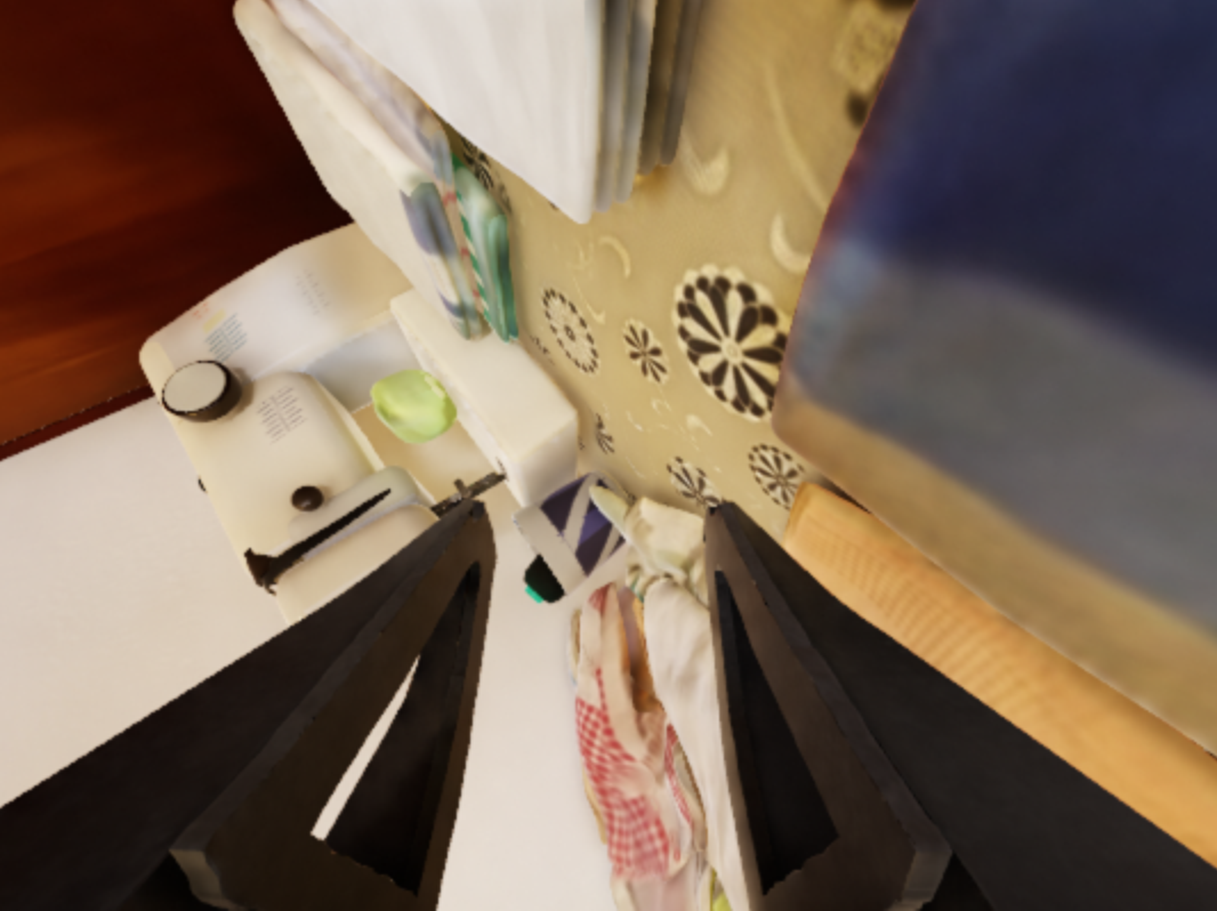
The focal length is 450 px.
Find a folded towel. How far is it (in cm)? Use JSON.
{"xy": [336, 117], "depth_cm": 28.6}
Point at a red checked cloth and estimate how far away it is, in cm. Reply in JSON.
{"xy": [622, 743], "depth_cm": 39.1}
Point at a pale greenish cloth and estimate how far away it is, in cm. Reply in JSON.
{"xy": [654, 537], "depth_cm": 33.5}
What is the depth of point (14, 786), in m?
0.39
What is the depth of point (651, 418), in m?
0.30
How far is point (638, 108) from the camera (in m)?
0.13
